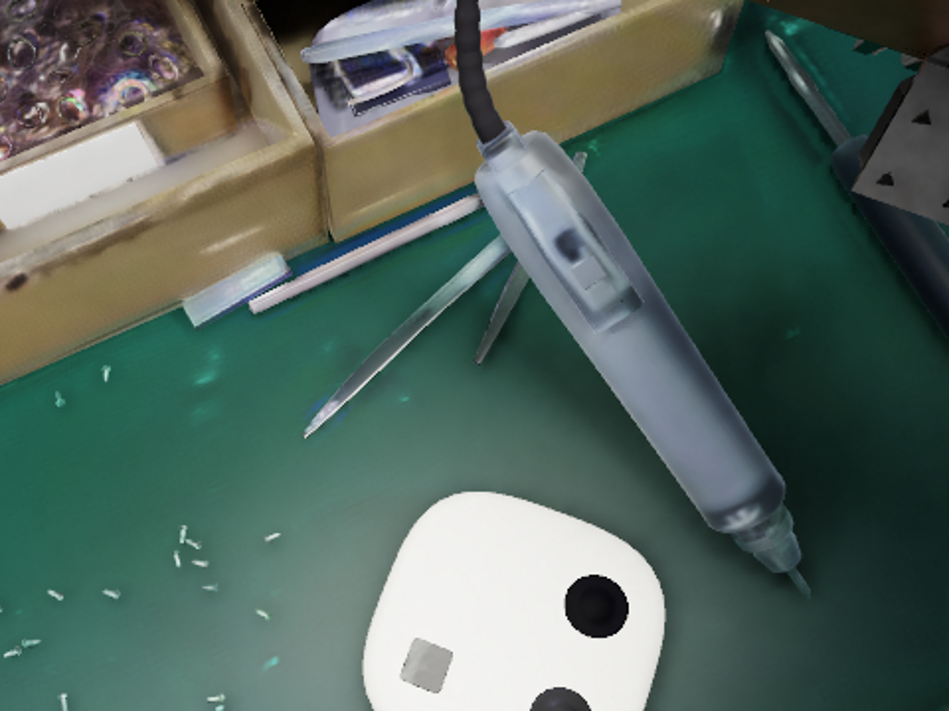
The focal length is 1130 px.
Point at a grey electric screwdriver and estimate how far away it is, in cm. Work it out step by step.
Pixel: (603, 307)
Opposite edges: (613, 390), (689, 337)
Apparent size = sqrt((689 - 613)^2 + (390 - 337)^2) = 93 px
Physical size ≈ 3.3 cm
Depth = focal length * physical size / apparent size = 1130 * 3.3 / 93 = 40.1 cm
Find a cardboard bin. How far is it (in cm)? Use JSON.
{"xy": [115, 241], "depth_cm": 48.2}
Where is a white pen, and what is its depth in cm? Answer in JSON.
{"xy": [267, 301], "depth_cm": 52.0}
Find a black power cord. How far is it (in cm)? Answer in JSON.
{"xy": [489, 125], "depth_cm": 38.9}
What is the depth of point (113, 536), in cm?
48.8
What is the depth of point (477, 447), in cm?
49.0
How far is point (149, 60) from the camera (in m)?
0.534
